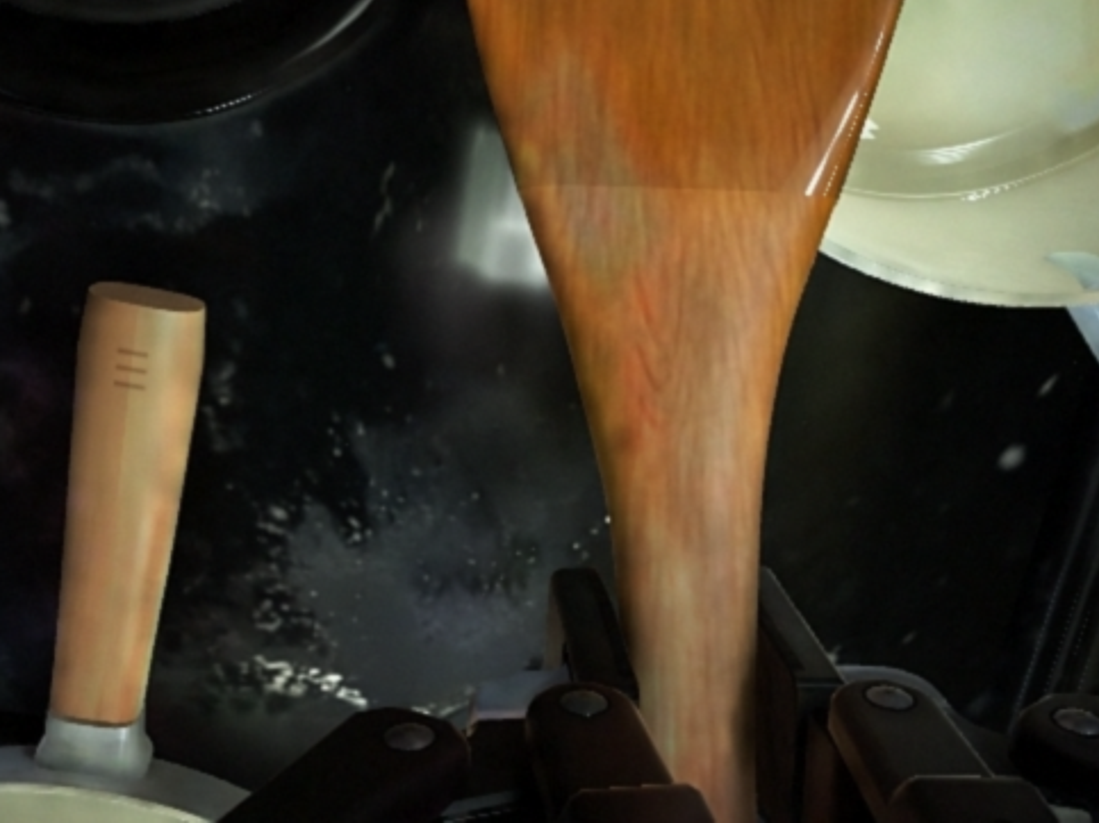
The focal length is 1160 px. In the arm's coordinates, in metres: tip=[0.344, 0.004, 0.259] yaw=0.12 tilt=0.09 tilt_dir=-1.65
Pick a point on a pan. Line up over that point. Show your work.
Pan: pixel (114, 353)
Spot straight below the gripper: (543, 270)
Gap right in the image ≈ -0.126 m
Gap up in the image ≈ -0.015 m
Image right, in the arm's axes = (cos(yaw), sin(yaw)) = (cos(0.12), sin(0.12)) = (0.993, 0.120)
Image up, in the arm's axes = (-sin(yaw), cos(yaw)) = (-0.120, 0.993)
Move = gap right × image right + gap up × image up = -0.126 × (0.993, 0.120) + (-0.015) × (-0.120, 0.993) = (-0.123, -0.030) m
New position = tip + move = (0.344, 0.004) + (-0.123, -0.030) = (0.221, -0.026) m
Length of the move = √((-0.123)² + (-0.030)²) = 0.127 m
Already lined up (within 0.02 m)? 0.127 ≥ 0.02, so no
